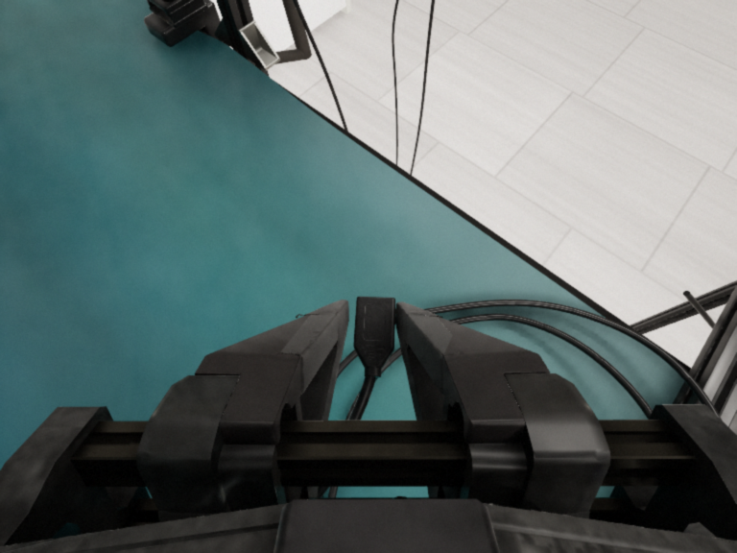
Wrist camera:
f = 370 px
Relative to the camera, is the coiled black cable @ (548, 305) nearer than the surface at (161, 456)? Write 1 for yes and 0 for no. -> 0
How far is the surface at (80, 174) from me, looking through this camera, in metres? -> 0.30 m.
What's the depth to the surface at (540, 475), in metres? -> Depth: 0.07 m.
